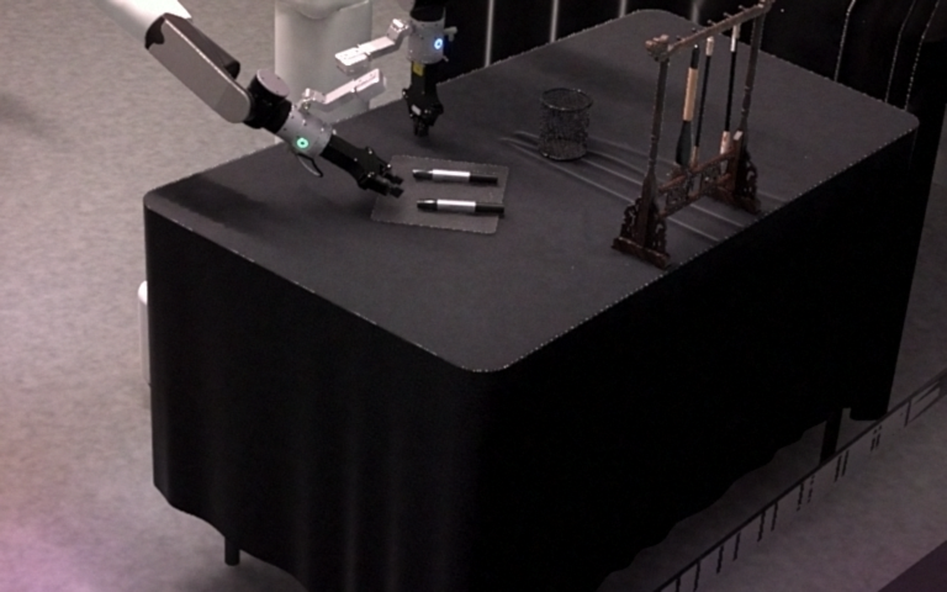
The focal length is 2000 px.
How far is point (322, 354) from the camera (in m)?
2.938
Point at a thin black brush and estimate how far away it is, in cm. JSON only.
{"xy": [708, 61], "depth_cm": 300.4}
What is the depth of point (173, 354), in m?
3.191
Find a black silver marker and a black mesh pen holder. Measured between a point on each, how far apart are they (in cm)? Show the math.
Black silver marker: pixel (461, 176), depth ≈ 321.3 cm
Black mesh pen holder: pixel (548, 146), depth ≈ 330.7 cm
Offset across the image ≈ 15.3 cm
Depth offset = 330.7 − 321.3 = 9.4 cm
Straight-line distance = √(offset across the image² + depth offset²) = √(15.3² + 9.4²) = 18.0 cm
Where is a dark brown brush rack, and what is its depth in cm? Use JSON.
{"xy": [736, 193], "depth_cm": 319.7}
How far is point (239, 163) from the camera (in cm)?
324.6
